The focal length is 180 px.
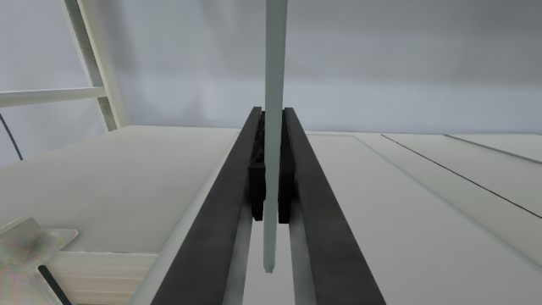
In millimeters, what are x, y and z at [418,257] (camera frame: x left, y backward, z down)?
(-117, -140, 83)

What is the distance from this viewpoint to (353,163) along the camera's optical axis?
0.968 ft

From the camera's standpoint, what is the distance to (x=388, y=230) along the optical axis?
6.48 inches

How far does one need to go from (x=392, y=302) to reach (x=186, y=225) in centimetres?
16.4

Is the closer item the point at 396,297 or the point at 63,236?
the point at 396,297

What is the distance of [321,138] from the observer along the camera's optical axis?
0.417 m

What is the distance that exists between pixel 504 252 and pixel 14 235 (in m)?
0.383

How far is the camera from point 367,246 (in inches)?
5.85

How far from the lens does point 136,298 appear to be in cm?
10.9

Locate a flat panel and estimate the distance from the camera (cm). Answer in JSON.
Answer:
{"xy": [273, 23], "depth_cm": 3.9}

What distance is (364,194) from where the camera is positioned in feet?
0.710

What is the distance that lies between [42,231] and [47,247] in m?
0.015

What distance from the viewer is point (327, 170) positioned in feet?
0.886

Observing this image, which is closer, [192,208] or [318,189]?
[318,189]

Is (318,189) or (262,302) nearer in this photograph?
(318,189)

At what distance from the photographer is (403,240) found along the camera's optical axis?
15.5 cm

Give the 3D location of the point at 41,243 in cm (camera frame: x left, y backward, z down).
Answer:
(18.2, -14.1, 7.2)
